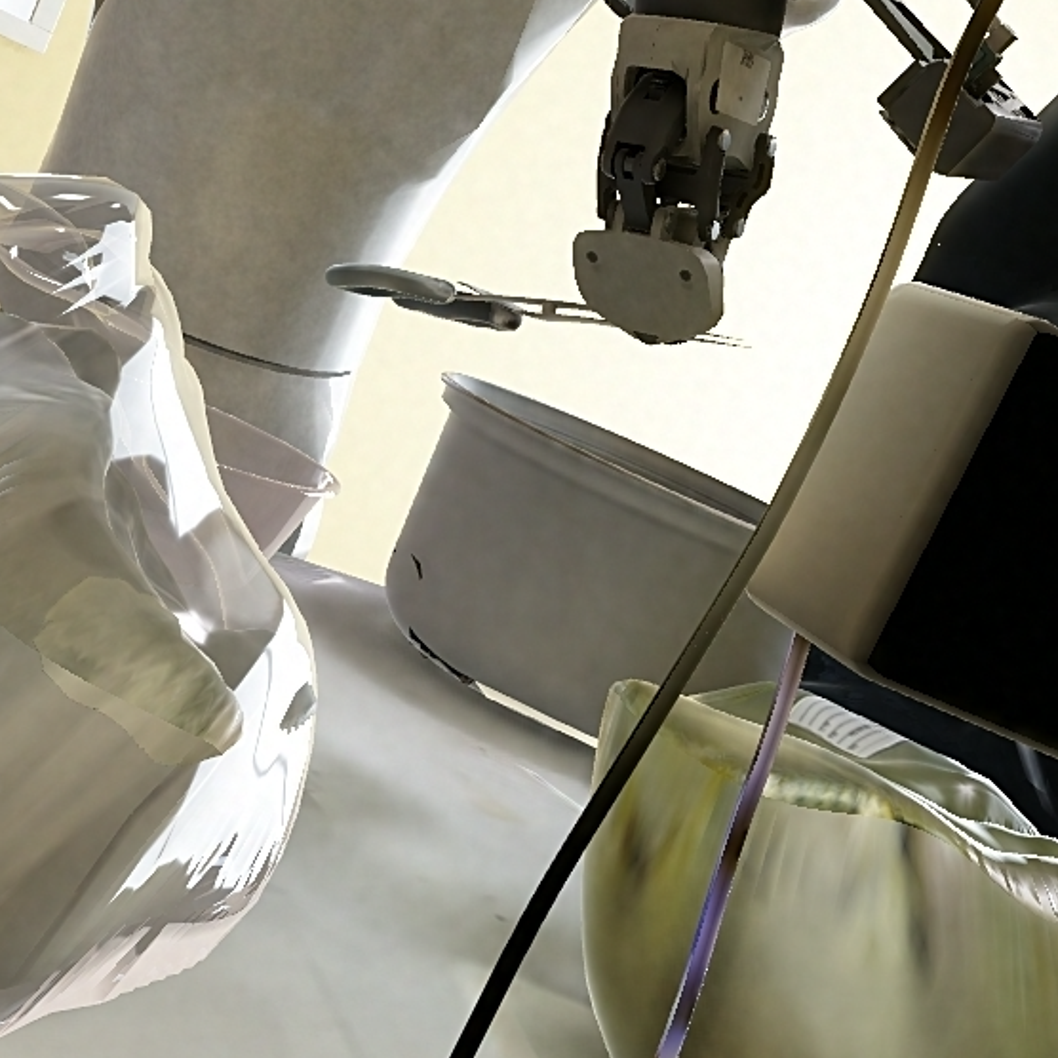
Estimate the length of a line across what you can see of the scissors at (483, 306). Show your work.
Real size ≈ 10.8 cm
Edge pixels: (325, 276), (570, 323)
Size in the image = √((570 − 325)² + (323 − 276)²) = 249 px
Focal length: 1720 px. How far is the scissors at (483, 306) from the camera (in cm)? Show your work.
Distance from the camera = focal length × real size ÷ size in the image = 1720 × 10.8 ÷ 249 = 74.6 cm
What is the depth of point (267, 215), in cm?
96.5
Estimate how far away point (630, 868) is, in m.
0.46
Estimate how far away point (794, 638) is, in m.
0.42
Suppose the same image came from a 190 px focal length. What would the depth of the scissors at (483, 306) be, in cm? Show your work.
Distance from the camera = focal length × real size ÷ size in the image = 190 × 10.8 ÷ 249 = 8.2 cm
